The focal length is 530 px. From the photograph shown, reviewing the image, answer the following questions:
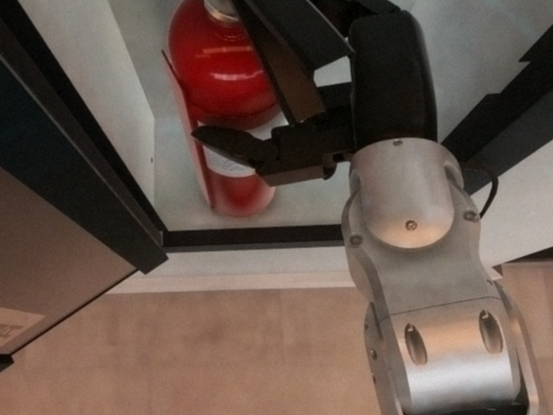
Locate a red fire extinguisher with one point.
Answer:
[253, 66]

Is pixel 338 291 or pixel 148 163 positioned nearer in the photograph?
pixel 148 163

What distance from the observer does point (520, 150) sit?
321 mm

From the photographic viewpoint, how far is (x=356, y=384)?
1.187 meters

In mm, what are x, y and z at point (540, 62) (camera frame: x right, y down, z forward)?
(117, -65, 252)

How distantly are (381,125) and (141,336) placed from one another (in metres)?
1.046

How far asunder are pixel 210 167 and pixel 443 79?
180 mm

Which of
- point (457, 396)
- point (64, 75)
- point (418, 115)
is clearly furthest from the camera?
point (418, 115)

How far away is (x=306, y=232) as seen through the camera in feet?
1.819

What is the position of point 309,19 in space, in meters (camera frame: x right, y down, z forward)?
(0.012, -0.069, 0.194)

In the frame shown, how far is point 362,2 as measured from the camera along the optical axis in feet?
0.961

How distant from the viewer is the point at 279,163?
284mm

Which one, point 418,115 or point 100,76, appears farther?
point 100,76

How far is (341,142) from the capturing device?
0.280 metres

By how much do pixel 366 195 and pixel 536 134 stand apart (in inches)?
4.75

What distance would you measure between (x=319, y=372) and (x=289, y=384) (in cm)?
7.2

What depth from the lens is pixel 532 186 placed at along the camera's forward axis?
0.577 metres

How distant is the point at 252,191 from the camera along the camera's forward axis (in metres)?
0.469
